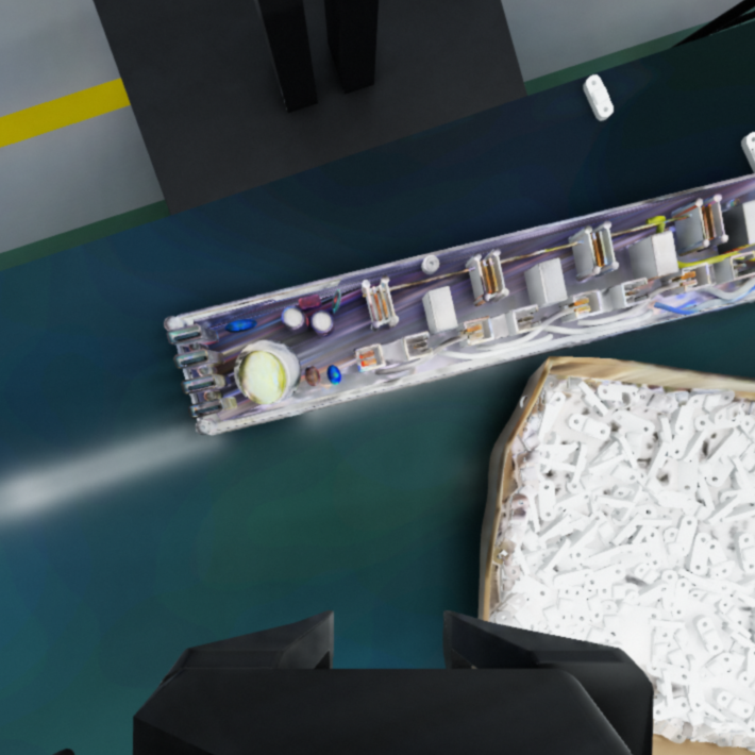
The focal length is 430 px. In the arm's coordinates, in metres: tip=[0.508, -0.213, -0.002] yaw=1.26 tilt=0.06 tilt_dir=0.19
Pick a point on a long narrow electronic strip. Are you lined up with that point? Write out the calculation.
Long narrow electronic strip: pixel (316, 330)
Going straight down, the gripper lands at: (377, 536)
Gap right in the picture ≈ -0.028 m
Gap up in the picture ≈ 0.108 m
Picture right, in the arm's axes = (cos(yaw), sin(yaw)) = (cos(1.26), sin(1.26)) = (0.306, 0.952)
Picture up, in the arm's axes = (-sin(yaw), cos(yaw)) = (-0.952, 0.306)
Move = gap right × picture right + gap up × picture up = -0.028 × (0.306, 0.952) + 0.108 × (-0.952, 0.306) = (-0.111, 0.006) m
Goal = tip + move = (0.508, -0.213) + (-0.111, 0.006) = (0.397, -0.207) m
Length of the move = √((-0.111)² + 0.006²) = 0.111 m
Lined up (within 0.02 m)? 0.111 ≥ 0.02, so no
